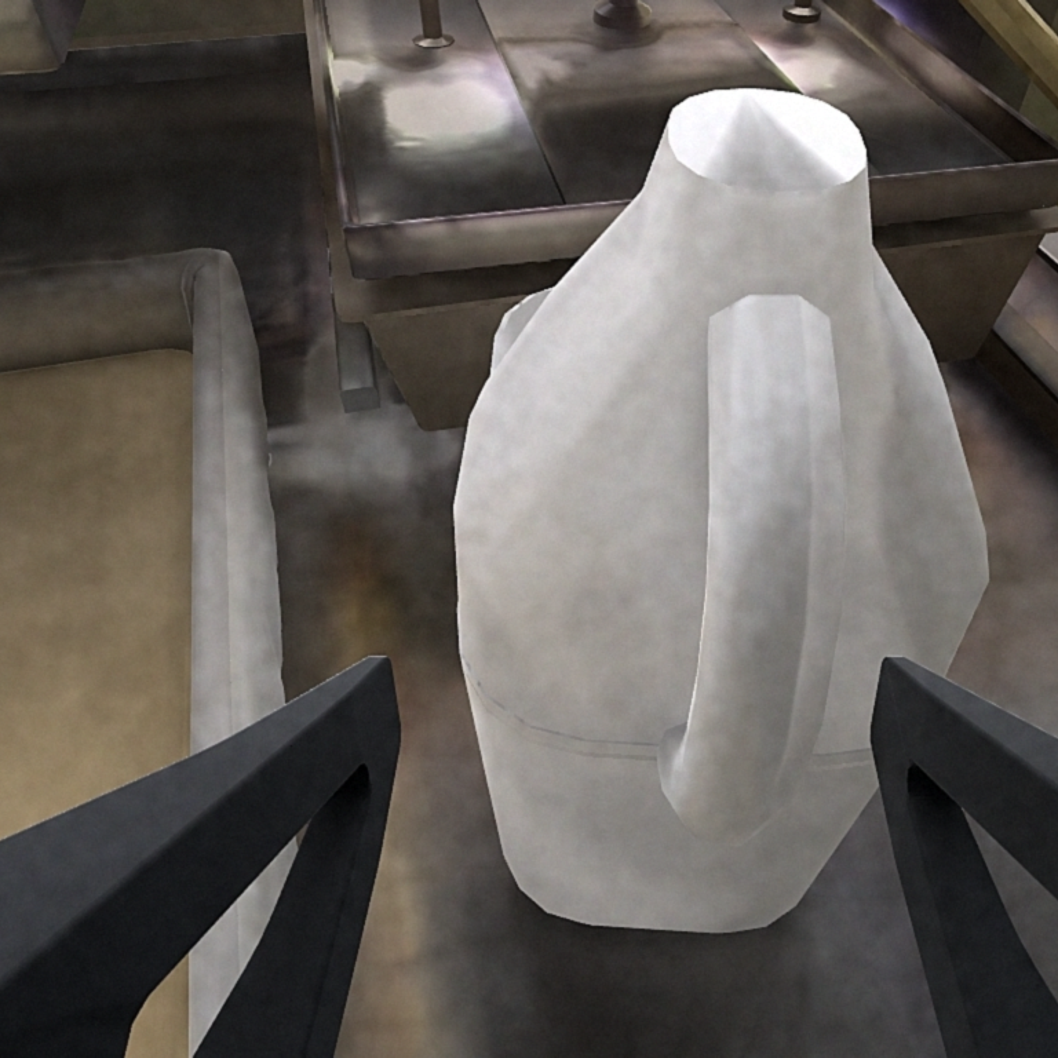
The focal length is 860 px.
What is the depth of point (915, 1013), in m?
0.282
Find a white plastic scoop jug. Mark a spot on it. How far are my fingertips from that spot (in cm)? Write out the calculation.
Where the fingertips would meet: pixel (636, 695), depth ≈ 11.7 cm
White plastic scoop jug: pixel (648, 726), depth ≈ 17.9 cm
Forward = object depth - fingertip depth = 17.9 - 11.7 = 6.2 cm
Right of the fingertips ≈ 0.4 cm
Down from the fingertips ≈ 1.9 cm
Distance = √(forward² + right² + down²) = √(6.2² + 0.4² + 1.9²) = 6.5 cm
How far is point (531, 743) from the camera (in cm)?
19.2
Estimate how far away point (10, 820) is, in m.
0.239
